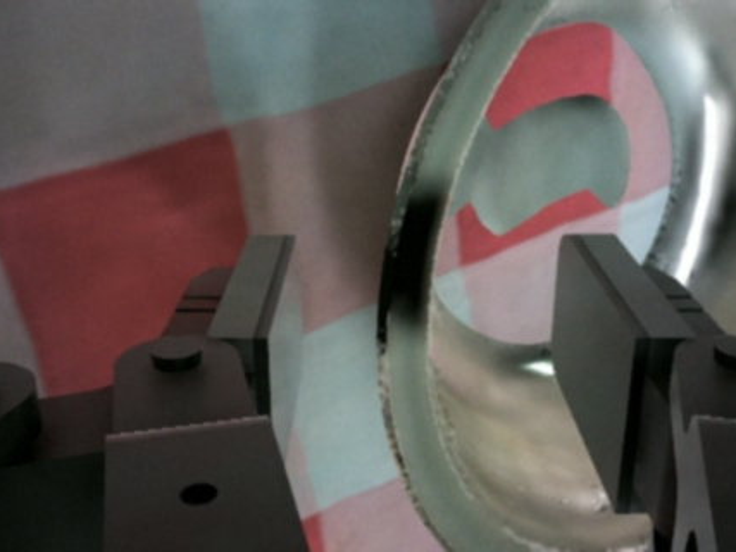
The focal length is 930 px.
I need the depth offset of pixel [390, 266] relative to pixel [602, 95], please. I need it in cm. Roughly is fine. Around -7 centimeters.
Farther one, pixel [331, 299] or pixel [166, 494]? Pixel [331, 299].
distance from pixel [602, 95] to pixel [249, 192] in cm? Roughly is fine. Around 8 centimeters.
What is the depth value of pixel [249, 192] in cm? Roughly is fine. Around 15 centimeters.
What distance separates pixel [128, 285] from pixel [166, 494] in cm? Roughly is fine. Around 9 centimeters.
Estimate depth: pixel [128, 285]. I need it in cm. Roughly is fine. Around 15 centimeters.
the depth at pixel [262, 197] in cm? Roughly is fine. Around 16 centimeters.
